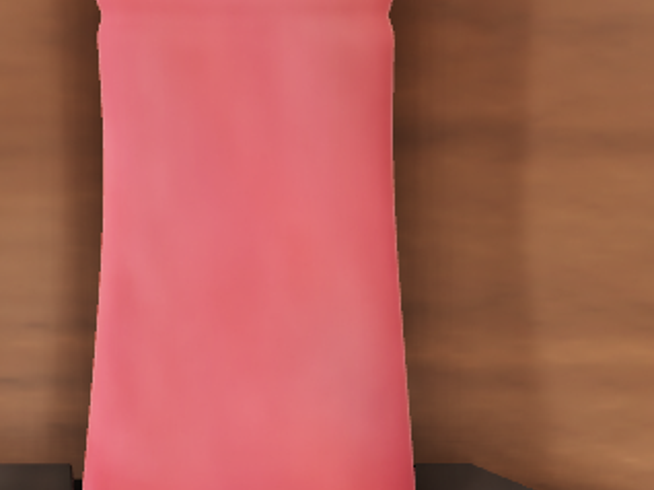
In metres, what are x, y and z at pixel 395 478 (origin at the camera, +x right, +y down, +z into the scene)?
(0.005, 0.015, 0.072)

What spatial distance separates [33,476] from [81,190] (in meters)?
0.02

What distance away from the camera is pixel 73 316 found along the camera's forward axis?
8.9 cm

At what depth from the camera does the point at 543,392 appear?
0.296 ft

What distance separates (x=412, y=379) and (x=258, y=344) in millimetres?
23

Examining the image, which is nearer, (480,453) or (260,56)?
(260,56)

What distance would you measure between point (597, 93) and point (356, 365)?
29 mm

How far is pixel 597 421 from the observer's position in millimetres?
91

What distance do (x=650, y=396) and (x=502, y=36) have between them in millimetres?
31

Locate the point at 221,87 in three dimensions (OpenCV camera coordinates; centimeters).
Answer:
(-0.6, -0.9, 6.9)

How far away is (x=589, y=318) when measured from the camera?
0.291ft

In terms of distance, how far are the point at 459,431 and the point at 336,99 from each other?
3.4cm

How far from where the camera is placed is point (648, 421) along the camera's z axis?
91 millimetres

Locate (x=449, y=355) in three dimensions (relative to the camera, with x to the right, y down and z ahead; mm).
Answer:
(10, 9, 90)

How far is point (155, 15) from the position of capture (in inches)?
2.70

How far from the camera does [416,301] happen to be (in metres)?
0.09

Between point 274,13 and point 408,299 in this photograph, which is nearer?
point 274,13

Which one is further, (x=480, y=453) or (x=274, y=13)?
(x=480, y=453)

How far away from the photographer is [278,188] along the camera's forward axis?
0.07 m

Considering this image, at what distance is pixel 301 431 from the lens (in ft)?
0.23
